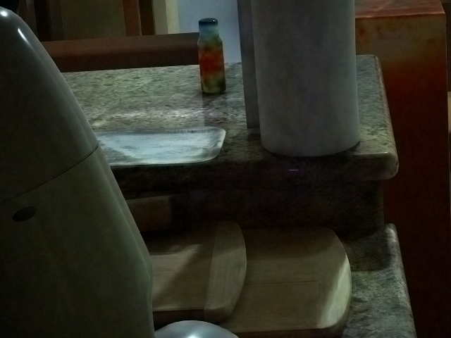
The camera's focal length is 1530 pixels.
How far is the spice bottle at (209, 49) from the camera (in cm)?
233.6
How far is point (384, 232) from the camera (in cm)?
204.1
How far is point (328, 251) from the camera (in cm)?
194.9
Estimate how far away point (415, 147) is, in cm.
291.1
